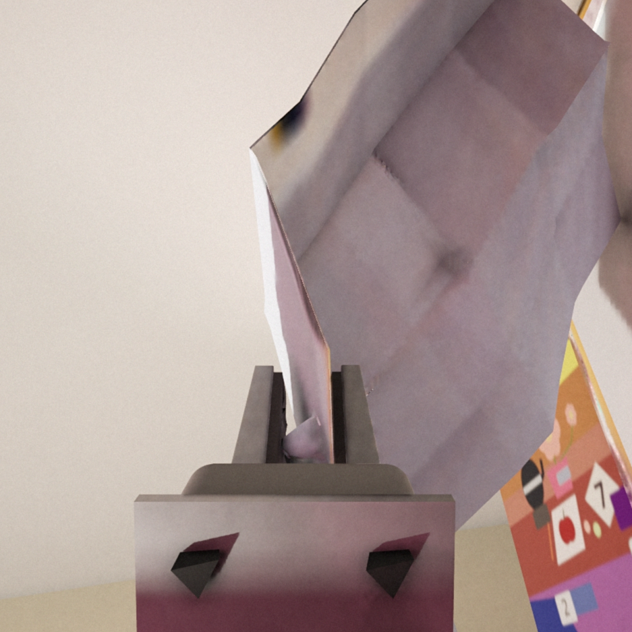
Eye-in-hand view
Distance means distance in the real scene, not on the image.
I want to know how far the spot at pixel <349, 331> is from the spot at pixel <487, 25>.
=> 15.6 centimeters
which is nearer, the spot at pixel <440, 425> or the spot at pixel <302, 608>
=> the spot at pixel <302, 608>
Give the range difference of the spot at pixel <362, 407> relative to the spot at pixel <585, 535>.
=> -38.6 centimeters
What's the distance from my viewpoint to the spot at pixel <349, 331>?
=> 23.8 centimeters
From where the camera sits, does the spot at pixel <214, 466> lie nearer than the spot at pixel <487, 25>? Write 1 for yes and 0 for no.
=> 1
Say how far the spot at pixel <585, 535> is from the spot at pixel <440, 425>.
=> 31.6 centimeters
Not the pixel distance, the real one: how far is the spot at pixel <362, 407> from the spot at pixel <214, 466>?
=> 7.1 centimeters
